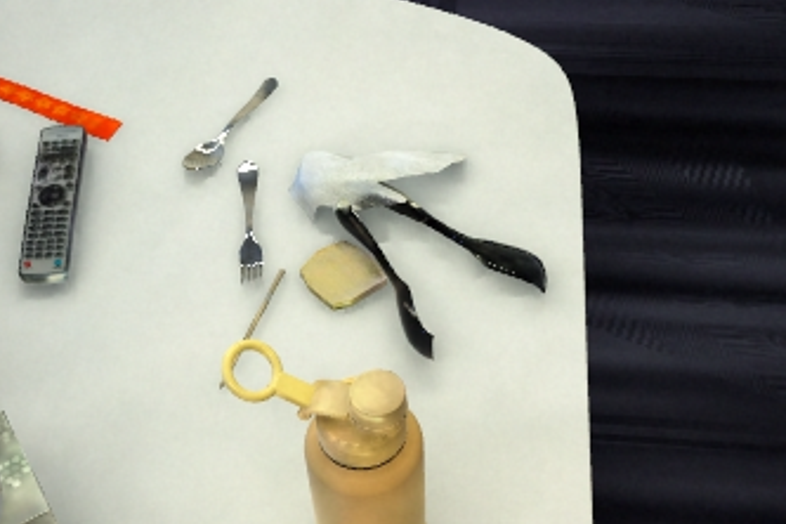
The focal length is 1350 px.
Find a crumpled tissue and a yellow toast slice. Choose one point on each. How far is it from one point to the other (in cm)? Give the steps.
Crumpled tissue: pixel (317, 173), depth: about 136.8 cm
Yellow toast slice: pixel (345, 263), depth: about 132.8 cm
Gap in the image plane: about 9.8 cm
Depth gap = 136.8 - 132.8 = 4.0 cm
Straight-line distance = sqrt(gap in the image plane^2 + depth gap^2) = sqrt(9.8^2 + 4.0^2) = 10.6 cm
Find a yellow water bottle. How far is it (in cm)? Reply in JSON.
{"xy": [381, 447], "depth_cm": 94.9}
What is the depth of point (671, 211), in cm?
233.3
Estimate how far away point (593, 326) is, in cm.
220.4
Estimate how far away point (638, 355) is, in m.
2.17
